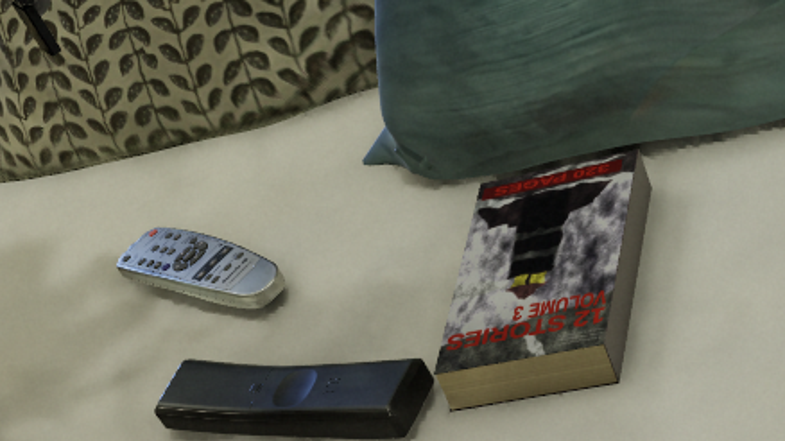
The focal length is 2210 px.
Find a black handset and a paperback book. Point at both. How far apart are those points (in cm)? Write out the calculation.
Black handset: at (208, 393), depth ≈ 139.1 cm
Paperback book: at (513, 318), depth ≈ 128.6 cm
Difference in the image plane ≈ 18.2 cm
Depth difference = 139.1 - 128.6 = 10.5 cm
Total distance = √(difference in the image plane² + depth difference²) = √(18.2² + 10.5²) = 21.0 cm
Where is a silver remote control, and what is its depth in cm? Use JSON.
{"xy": [246, 282], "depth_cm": 146.3}
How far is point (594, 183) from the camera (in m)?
1.342
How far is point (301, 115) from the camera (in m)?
1.613
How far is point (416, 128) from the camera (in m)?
1.448
